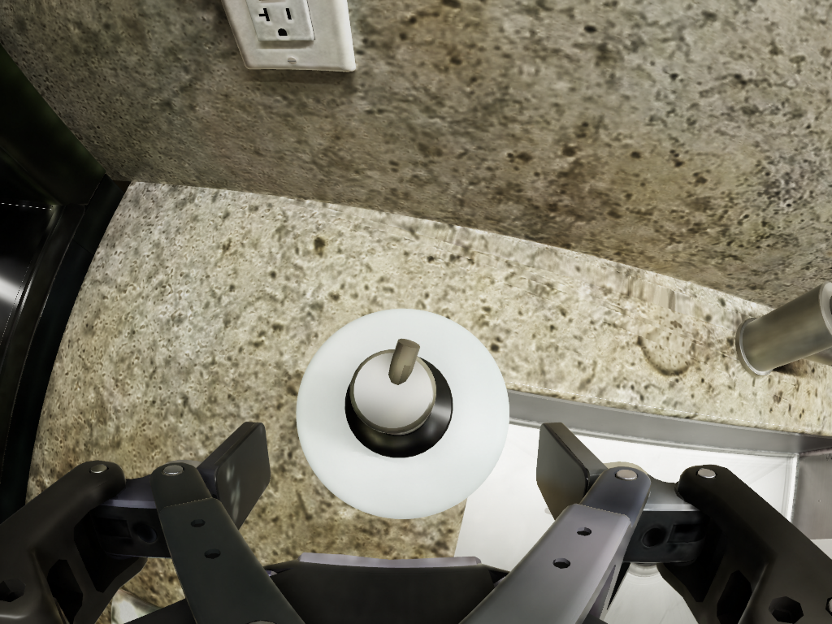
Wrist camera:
Query: To have my jaws aim straight at the point at [613, 32], which way in my camera view: up or down?
Result: up
Query: Q: fingertip offset to the point at [85, 283] in gripper frame? (Unit: inches) Count left and down and forward as positive.
Result: +12.8, -2.1, +7.4
Query: Should the end effector go left or right so it's aligned with the point at [464, 309]?
Result: right
Query: Is the point at [613, 32] further left than the gripper is? (Y/N)
Result: N
Query: Up or down, in the image from the gripper's camera, to point the fingers at the point at [464, 309]?
Result: up
Query: What is the forward (approach-axis) distance from the jaw tips to the point at [613, 32]? (Unit: inches)
Result: 0.8
